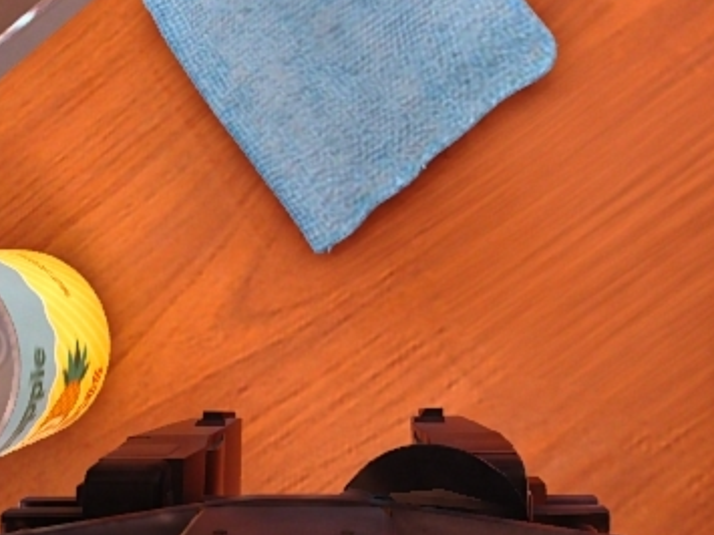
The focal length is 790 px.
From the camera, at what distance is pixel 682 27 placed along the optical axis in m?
0.243

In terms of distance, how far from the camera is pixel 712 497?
0.244 meters

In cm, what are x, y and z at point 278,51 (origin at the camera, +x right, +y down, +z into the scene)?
(-2.5, -7.0, 25.2)

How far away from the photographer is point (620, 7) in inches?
9.68

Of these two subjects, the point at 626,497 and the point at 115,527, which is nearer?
the point at 115,527

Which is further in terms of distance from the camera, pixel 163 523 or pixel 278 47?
pixel 278 47

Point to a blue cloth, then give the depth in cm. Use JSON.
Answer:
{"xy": [296, 17], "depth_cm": 25.2}

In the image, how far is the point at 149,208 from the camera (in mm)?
268

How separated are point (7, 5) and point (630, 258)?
0.587 meters

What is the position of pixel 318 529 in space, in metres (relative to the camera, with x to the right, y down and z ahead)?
(-0.005, 0.034, 0.102)

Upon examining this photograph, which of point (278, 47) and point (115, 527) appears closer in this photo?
point (115, 527)

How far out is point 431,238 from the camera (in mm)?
255

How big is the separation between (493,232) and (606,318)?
4.5 cm

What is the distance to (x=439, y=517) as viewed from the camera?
0.364 ft

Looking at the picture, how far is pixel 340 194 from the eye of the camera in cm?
25.0

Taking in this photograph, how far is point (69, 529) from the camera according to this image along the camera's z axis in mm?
113

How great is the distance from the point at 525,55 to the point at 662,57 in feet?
0.145

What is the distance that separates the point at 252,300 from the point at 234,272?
0.44 inches
